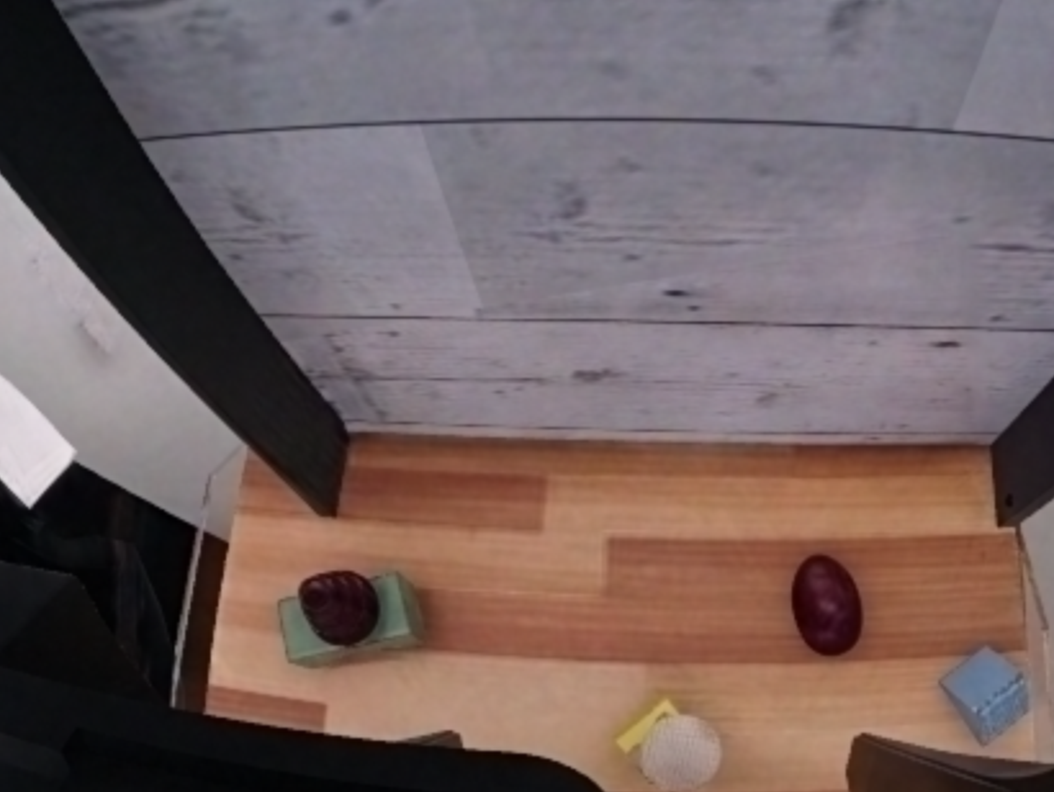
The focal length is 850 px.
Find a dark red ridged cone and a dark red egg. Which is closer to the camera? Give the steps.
Dark red ridged cone: pixel (348, 608), depth: about 31.8 cm
Dark red egg: pixel (823, 585), depth: about 36.0 cm
Depths: 31.8 < 36.0
Closer to the camera: dark red ridged cone
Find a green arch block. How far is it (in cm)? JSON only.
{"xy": [389, 633], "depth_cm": 33.8}
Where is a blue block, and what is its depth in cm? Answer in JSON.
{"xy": [973, 687], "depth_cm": 33.6}
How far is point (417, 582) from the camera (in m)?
0.38
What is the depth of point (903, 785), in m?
0.11
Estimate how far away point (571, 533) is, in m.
0.39
